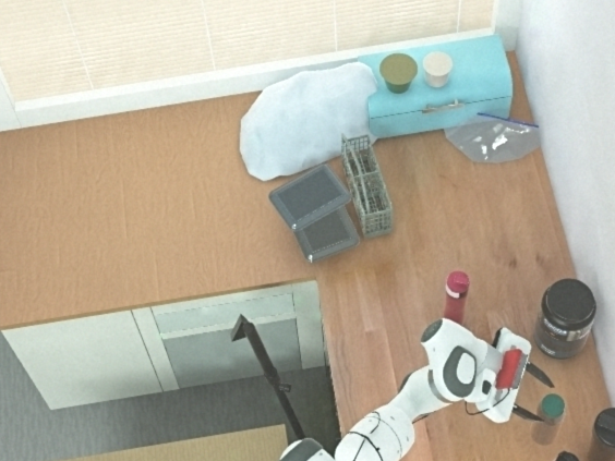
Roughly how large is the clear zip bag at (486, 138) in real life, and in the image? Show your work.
True size ≈ 25.6 cm
Edge pixels: (443, 129), (534, 149)
Apparent size = sqrt((534 - 443)^2 + (149 - 129)^2) = 93 px
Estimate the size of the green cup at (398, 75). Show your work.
True size ≈ 10.7 cm
Edge pixels: (398, 53), (398, 93)
Apparent size = 93 - 53 = 40 px
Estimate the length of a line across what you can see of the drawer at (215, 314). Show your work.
True size ≈ 37.7 cm
Edge pixels: (157, 324), (293, 302)
Apparent size = sqrt((293 - 157)^2 + (324 - 302)^2) = 138 px
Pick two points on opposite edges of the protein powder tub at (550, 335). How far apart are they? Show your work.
True size ≈ 12.7 cm
Edge pixels: (536, 317), (588, 332)
Apparent size = sqrt((588 - 536)^2 + (332 - 317)^2) = 54 px
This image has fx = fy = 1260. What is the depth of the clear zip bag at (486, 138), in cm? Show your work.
Depth = focal length * true size / apparent size = 1260 * 25.6 / 93 = 346.8 cm
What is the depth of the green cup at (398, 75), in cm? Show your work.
Depth = focal length * true size / apparent size = 1260 * 10.7 / 40 = 337.1 cm
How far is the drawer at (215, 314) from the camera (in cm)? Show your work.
Depth = focal length * true size / apparent size = 1260 * 37.7 / 138 = 344.2 cm
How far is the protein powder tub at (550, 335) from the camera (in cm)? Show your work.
Depth = focal length * true size / apparent size = 1260 * 12.7 / 54 = 296.3 cm
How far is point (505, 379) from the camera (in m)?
2.778
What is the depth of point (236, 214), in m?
3.431
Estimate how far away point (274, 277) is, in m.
3.323
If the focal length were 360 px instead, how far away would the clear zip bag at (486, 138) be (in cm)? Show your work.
Depth = focal length * true size / apparent size = 360 * 25.6 / 93 = 99.1 cm
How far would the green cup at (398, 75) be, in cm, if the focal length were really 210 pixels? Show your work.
Depth = focal length * true size / apparent size = 210 * 10.7 / 40 = 56.2 cm
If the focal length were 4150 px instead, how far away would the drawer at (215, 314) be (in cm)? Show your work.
Depth = focal length * true size / apparent size = 4150 * 37.7 / 138 = 1133.7 cm
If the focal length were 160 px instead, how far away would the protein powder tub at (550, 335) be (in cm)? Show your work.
Depth = focal length * true size / apparent size = 160 * 12.7 / 54 = 37.6 cm
